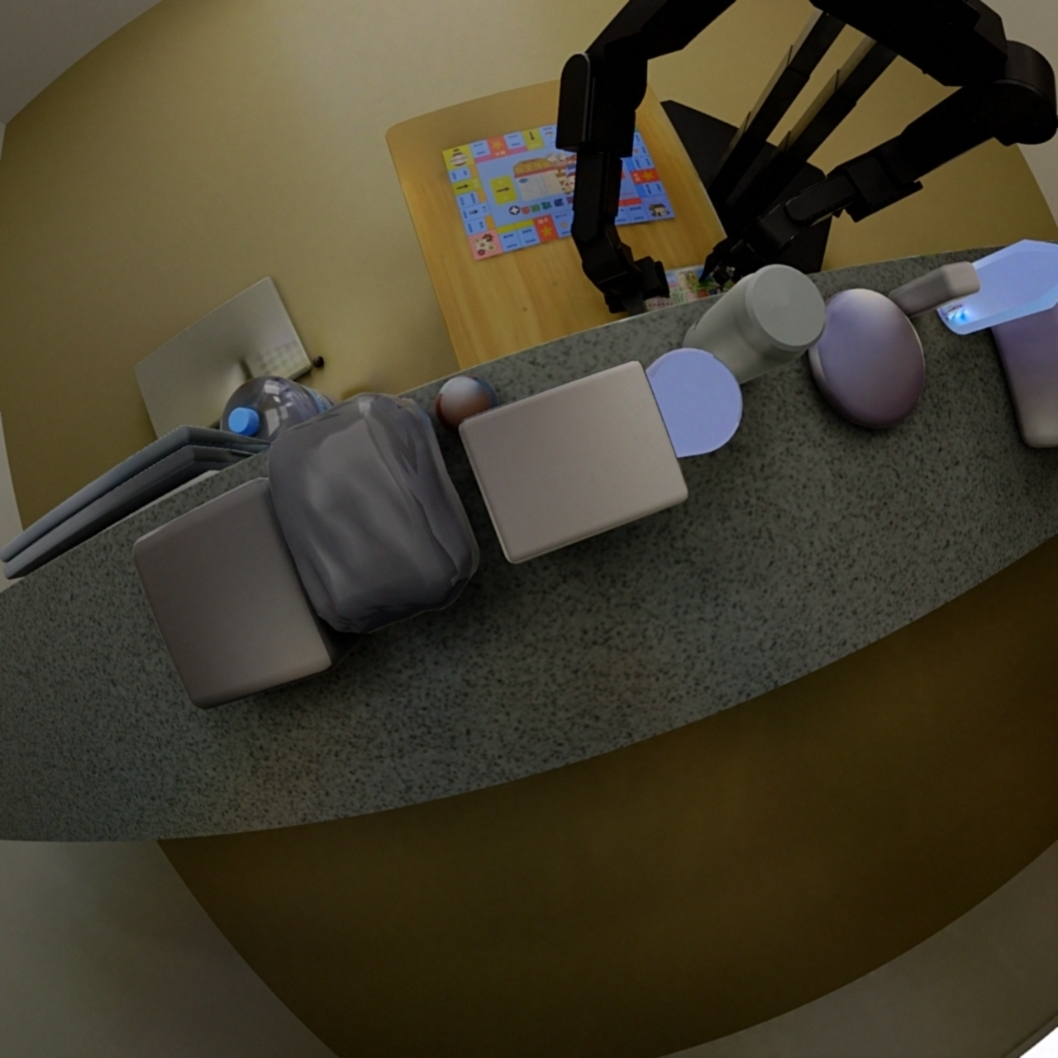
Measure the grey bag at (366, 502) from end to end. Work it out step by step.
Actual size: about 19.1 cm
Edge pixels: (331, 407), (410, 618)
Size in the image = sqrt((410 - 331)^2 + (618 - 407)^2) = 225 px
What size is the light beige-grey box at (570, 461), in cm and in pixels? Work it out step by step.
Actual size: about 13.9 cm
Edge pixels: (481, 494), (666, 426)
Size in the image = sqrt((666 - 481)^2 + (494 - 426)^2) = 197 px
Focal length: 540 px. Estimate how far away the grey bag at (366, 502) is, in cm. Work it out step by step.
Distance = focal length * actual size / size in the image = 540 * 19.1 / 225 = 45.8 cm
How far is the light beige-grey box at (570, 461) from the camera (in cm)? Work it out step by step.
Distance = focal length * actual size / size in the image = 540 * 13.9 / 197 = 38.1 cm
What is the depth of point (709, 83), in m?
1.369
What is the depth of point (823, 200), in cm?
69.8
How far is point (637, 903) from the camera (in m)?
1.633
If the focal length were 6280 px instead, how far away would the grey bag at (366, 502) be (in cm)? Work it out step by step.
Distance = focal length * actual size / size in the image = 6280 * 19.1 / 225 = 533.1 cm
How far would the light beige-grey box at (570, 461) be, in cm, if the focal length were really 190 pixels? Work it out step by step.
Distance = focal length * actual size / size in the image = 190 * 13.9 / 197 = 13.4 cm
